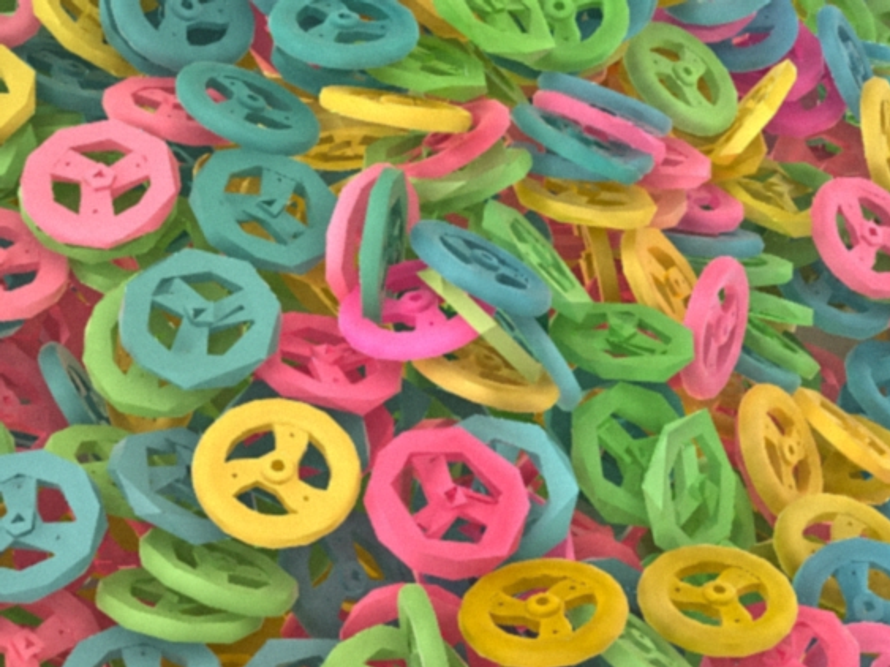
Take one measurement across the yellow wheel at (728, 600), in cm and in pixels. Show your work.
True span ≈ 3.0 cm
Endpoints: (637, 595), (796, 605)
Span in pixels = √((796 − 637)² + (605 − 595)²) = 159 px
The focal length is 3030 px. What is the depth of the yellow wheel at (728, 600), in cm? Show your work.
Distance = focal length × true span / span in pixels = 3030 × 3.0 / 159 = 57.2 cm
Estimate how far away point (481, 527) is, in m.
0.572
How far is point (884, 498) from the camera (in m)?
0.658
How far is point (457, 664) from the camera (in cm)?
54.7
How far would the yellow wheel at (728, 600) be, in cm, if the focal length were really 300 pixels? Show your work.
Distance = focal length × true span / span in pixels = 300 × 3.0 / 159 = 5.7 cm
